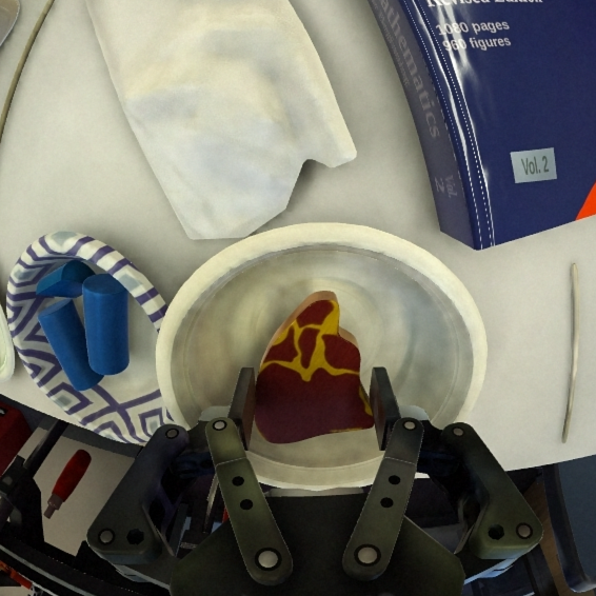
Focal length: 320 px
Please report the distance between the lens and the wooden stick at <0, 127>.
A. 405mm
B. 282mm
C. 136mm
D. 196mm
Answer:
C
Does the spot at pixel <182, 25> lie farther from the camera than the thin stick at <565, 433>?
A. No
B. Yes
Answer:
A
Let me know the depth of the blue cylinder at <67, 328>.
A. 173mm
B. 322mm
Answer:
A
